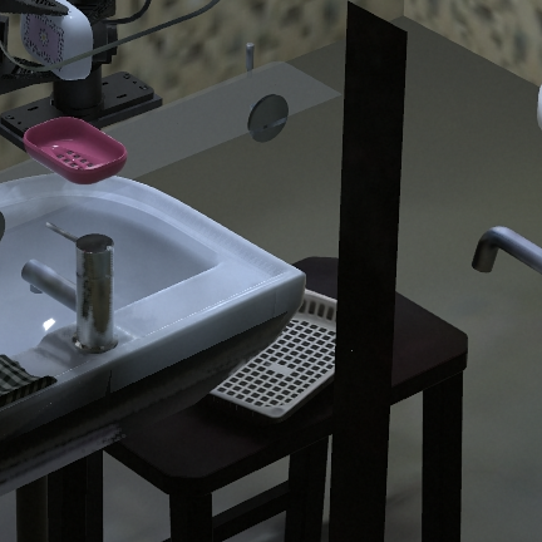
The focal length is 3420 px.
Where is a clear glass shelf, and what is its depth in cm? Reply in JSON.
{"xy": [38, 187], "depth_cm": 372.1}
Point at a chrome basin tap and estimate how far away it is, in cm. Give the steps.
Pixel: (88, 280)
Opposite edges: (94, 233), (94, 353)
Span in the image = 353 - 233 = 120 px
Actual span ≈ 14.0 cm
Depth = focal length · actual span / span in the image = 3420 · 14.0 / 120 = 399.0 cm
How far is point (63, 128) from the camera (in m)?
3.811
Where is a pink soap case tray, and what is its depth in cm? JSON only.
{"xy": [45, 141], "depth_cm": 380.0}
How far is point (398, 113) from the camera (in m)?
3.881
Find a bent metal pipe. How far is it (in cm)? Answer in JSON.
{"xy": [540, 262], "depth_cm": 443.5}
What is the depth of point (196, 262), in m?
4.112
